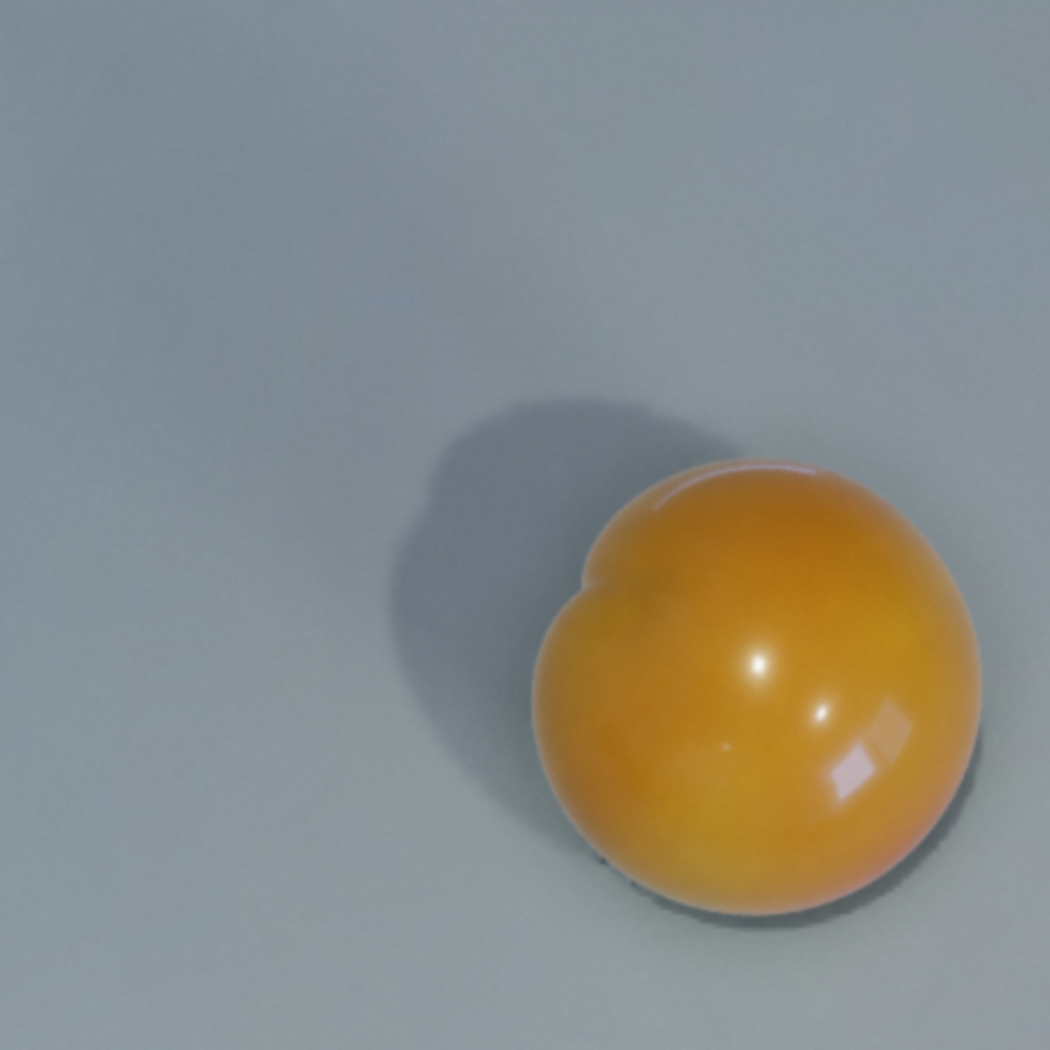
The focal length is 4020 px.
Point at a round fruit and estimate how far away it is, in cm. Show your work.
Pixel: (813, 734)
Edges: (654, 891), (871, 488)
Apparent size = sqrt((871 - 654)**2 + (891 - 488)**2) = 458 px
Actual size ~ 6.1 cm
Depth = focal length * actual size / apparent size = 4020 * 6.1 / 458 = 53.5 cm
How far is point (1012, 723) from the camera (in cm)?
56.9
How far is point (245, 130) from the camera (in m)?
0.594
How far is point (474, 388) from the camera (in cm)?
58.2
